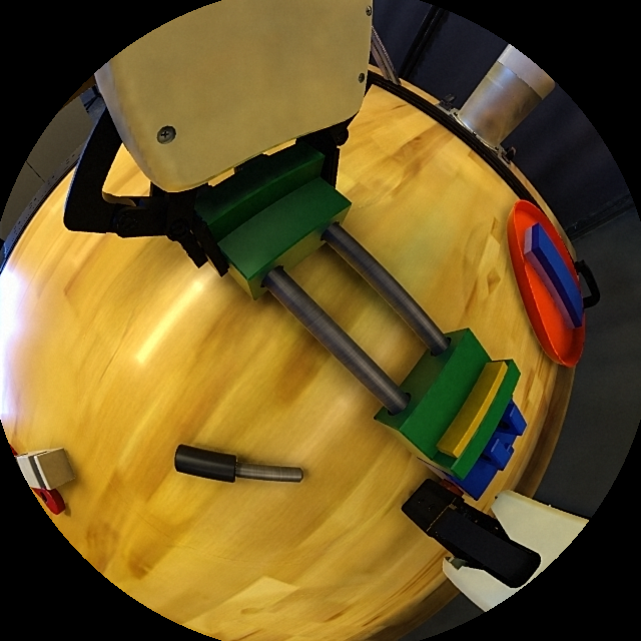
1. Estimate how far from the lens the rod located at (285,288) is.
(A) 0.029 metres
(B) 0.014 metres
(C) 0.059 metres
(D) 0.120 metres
D
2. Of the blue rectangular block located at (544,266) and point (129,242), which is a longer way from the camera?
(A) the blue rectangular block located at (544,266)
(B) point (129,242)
A
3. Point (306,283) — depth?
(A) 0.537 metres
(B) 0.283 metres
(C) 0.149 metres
C
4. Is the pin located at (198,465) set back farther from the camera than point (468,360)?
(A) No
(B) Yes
A
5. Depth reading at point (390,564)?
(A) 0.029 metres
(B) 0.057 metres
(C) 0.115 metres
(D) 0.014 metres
C
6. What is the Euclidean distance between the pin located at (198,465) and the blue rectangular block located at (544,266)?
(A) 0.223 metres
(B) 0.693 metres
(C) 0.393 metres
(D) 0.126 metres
C
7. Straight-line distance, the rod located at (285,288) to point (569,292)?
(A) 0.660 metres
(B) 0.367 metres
B
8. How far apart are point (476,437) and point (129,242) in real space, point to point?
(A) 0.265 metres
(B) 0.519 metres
A
